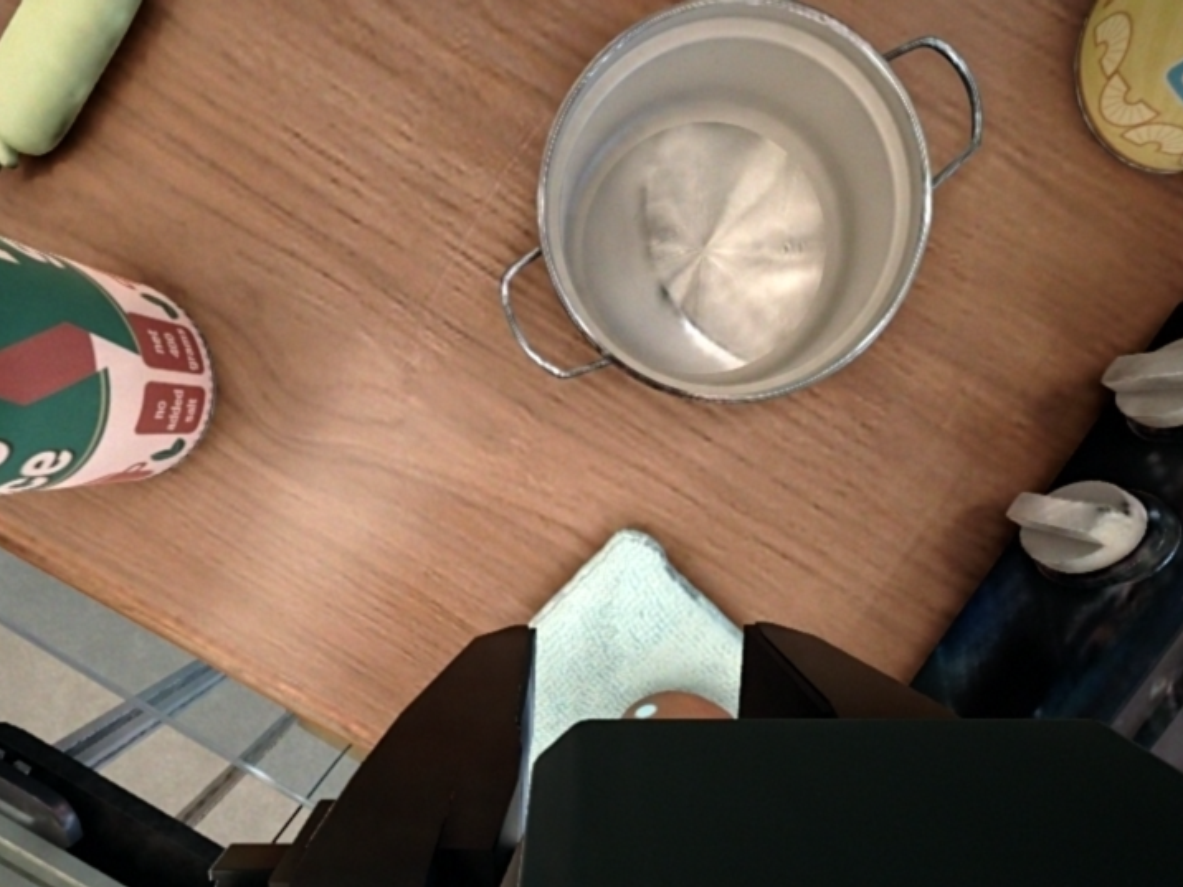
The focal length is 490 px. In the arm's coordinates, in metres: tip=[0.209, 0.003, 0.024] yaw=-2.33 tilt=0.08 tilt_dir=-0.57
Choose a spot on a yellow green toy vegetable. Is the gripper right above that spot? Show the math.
Yellow green toy vegetable: pixel (53, 48)
Where the gripper would land: (615, 577)
Gap right in the picture: about -0.163 m
Gap up in the picture: about 0.156 m
Picture right, in the arm's axes = (cos(yaw), sin(yaw)) = (cos(-2.33), sin(-2.33)) = (-0.688, -0.725)
Picture up, in the arm's axes = (-sin(yaw), cos(yaw)) = (0.725, -0.688)
Move = gap right * picture right + gap up * picture up = -0.163 * (-0.688, -0.725) + 0.156 * (0.725, -0.688) = (0.225, 0.011) m
Goal = tip + move = (0.209, 0.003) + (0.225, 0.011) = (0.434, 0.014) m
Distance to move = sqrt(0.225^2 + 0.011^2) = 0.225 m
Lined up (within 0.02 m)? 0.225 >= 0.02, so no
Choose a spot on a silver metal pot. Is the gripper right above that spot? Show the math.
Silver metal pot: pixel (669, 213)
Where the gripper would land: (615, 577)
Gap right in the picture: about 0.016 m
Gap up in the picture: about 0.115 m
Picture right, in the arm's axes = (cos(yaw), sin(yaw)) = (cos(-2.33), sin(-2.33)) = (-0.688, -0.725)
Picture up, in the arm's axes = (-sin(yaw), cos(yaw)) = (0.725, -0.688)
Move = gap right * picture right + gap up * picture up = 0.016 * (-0.688, -0.725) + 0.115 * (0.725, -0.688) = (0.072, -0.091) m
Goal = tip + move = (0.209, 0.003) + (0.072, -0.091) = (0.281, -0.088) m
Distance to move = sqrt(0.072^2 + (-0.091)^2) = 0.116 m
Lined up (within 0.02 m)? 0.116 >= 0.02, so no
